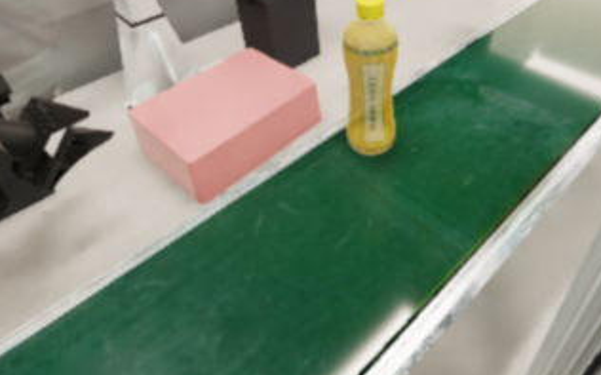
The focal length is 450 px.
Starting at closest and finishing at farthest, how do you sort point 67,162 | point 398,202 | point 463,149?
point 398,202, point 463,149, point 67,162

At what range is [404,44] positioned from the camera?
3.772 ft

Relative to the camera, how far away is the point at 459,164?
58.5cm

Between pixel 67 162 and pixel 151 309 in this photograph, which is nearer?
pixel 151 309

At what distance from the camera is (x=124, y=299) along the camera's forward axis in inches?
20.65

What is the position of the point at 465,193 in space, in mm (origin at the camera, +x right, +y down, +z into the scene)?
(213, 1, 554)

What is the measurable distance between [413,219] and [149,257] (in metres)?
0.31

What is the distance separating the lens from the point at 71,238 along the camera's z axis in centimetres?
85.4

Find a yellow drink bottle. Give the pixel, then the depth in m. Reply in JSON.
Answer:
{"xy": [368, 63], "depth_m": 0.494}

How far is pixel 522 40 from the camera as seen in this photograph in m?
0.76

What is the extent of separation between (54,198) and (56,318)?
468 mm

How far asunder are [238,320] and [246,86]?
21.84 inches

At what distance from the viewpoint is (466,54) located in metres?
0.75

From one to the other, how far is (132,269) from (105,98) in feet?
2.35

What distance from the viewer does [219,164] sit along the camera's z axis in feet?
2.75

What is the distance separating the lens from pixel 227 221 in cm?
57.3

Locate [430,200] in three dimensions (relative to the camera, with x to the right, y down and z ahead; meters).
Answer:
(0.168, 0.010, 0.553)
